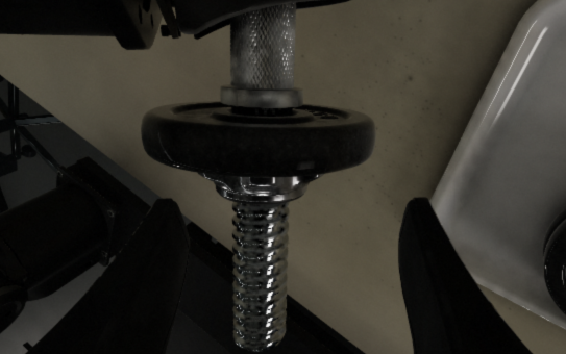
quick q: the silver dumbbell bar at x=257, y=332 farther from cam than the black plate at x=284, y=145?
yes

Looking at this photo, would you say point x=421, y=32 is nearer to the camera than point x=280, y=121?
no

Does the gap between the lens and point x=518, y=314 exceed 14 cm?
yes

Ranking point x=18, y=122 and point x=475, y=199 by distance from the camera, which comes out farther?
Point x=18, y=122 is further.

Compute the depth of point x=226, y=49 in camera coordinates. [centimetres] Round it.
Its depth is about 33 cm.

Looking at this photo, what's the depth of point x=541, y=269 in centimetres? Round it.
About 27 cm.

